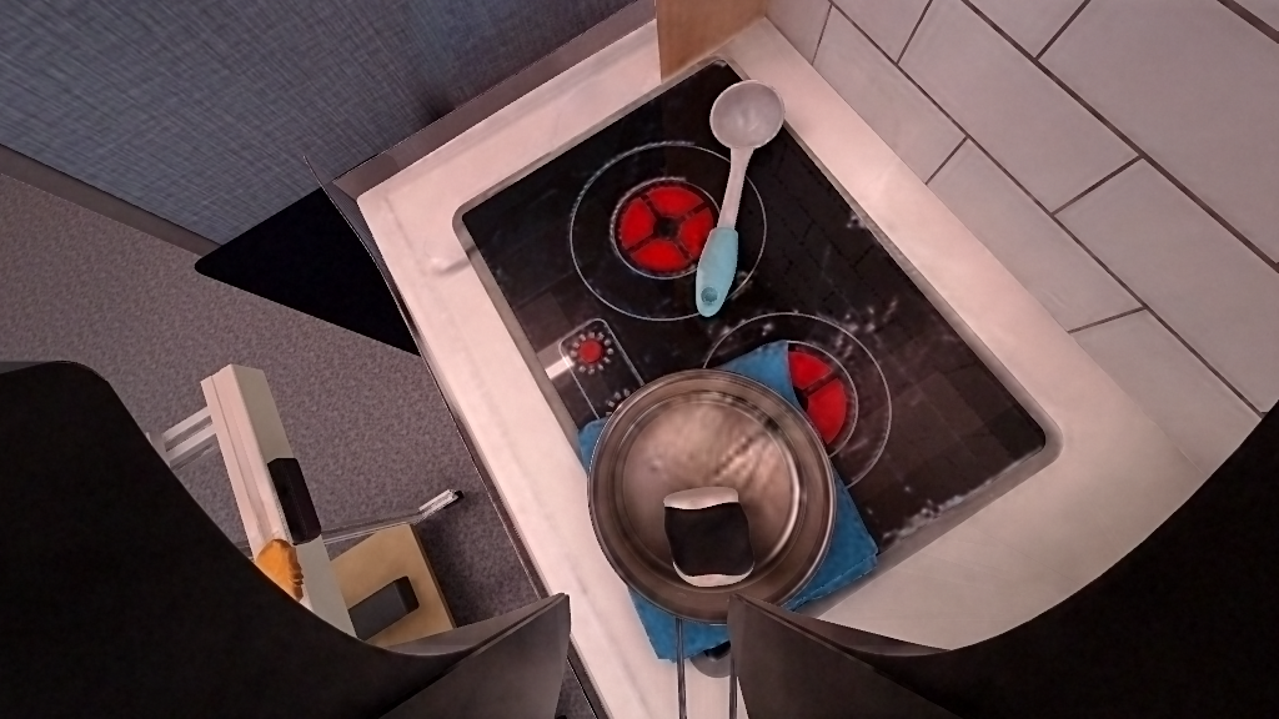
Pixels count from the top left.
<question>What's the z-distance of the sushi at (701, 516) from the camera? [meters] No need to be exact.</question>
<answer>0.16</answer>
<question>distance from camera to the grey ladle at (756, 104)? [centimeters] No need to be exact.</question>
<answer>23</answer>
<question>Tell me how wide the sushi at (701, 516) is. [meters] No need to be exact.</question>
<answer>0.03</answer>
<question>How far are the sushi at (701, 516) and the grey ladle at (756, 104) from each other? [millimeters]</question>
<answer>216</answer>
